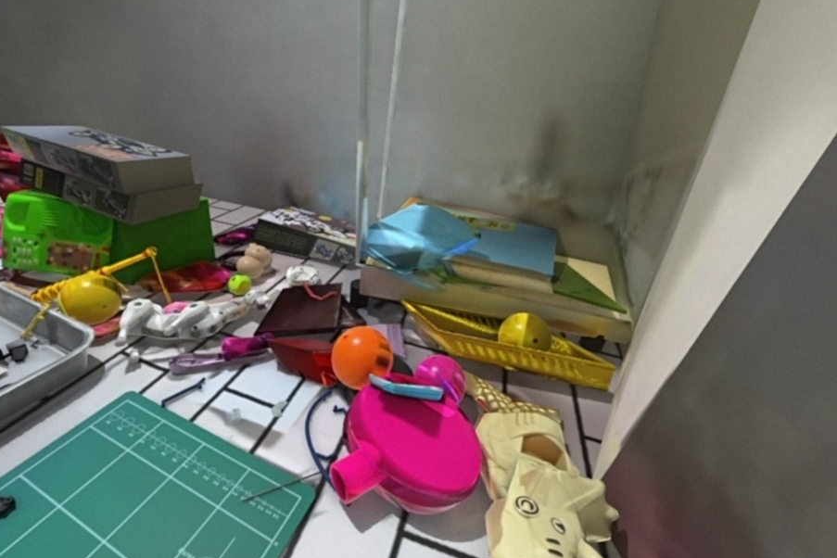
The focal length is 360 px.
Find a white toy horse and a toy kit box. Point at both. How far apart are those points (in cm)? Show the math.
White toy horse: pixel (194, 324), depth ≈ 41.6 cm
Toy kit box: pixel (162, 175), depth ≈ 47.7 cm
Gap in the image plane ≈ 20.0 cm
Depth gap = 47.7 - 41.6 = 6.1 cm
Straight-line distance = √(gap in the image plane² + depth gap²) = √(20.0² + 6.1²) = 20.9 cm
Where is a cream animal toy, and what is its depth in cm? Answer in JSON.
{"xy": [536, 539], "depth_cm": 22.0}
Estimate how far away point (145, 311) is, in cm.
41.7
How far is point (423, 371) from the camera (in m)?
0.354
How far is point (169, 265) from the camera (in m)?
0.564
